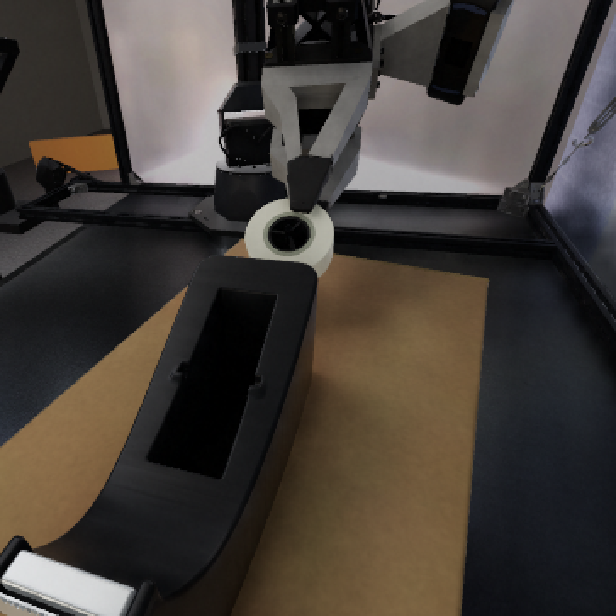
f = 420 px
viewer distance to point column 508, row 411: 15 in
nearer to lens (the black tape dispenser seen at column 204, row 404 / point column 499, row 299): The black tape dispenser seen at column 204, row 404
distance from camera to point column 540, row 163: 29 in
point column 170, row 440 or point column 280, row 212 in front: Point column 170, row 440
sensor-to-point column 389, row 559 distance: 6 in
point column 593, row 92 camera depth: 27 in
